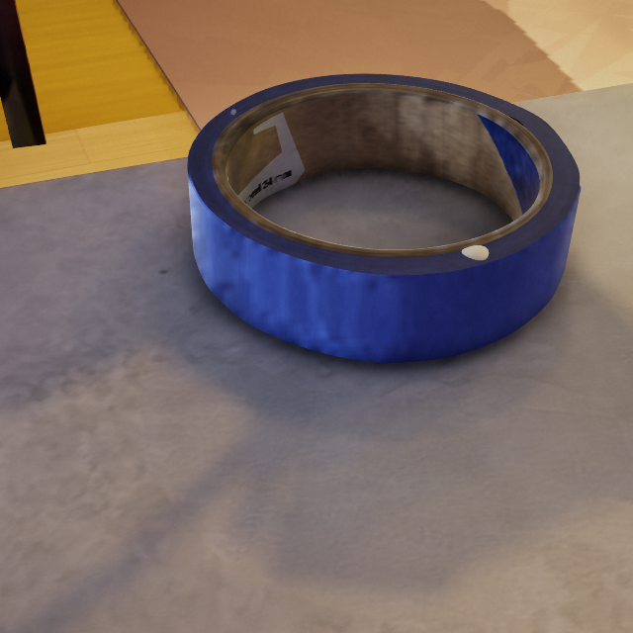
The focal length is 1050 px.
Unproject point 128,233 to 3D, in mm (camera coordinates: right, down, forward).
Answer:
(-49, -21, 272)

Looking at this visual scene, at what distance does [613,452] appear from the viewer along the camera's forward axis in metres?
0.21

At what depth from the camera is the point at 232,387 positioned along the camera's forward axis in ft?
0.74

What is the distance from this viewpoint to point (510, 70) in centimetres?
206.4

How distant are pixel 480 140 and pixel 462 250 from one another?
6.5cm

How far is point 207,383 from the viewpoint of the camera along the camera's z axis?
22.7 centimetres

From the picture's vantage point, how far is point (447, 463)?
0.21 m

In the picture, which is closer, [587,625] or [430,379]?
[587,625]

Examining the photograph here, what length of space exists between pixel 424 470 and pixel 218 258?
70 millimetres

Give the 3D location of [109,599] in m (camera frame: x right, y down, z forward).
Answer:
(-0.036, 0.050, 0.183)

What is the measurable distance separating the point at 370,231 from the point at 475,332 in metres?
0.05

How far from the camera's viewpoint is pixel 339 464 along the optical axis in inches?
8.23

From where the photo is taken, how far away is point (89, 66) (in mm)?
2067

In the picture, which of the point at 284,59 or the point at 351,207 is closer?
the point at 351,207

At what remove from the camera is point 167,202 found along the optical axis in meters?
0.28

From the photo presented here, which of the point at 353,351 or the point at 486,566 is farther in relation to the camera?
the point at 353,351

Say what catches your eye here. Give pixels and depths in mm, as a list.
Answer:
- blue masking tape (379, 307): 222 mm

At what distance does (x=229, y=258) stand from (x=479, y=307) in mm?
57
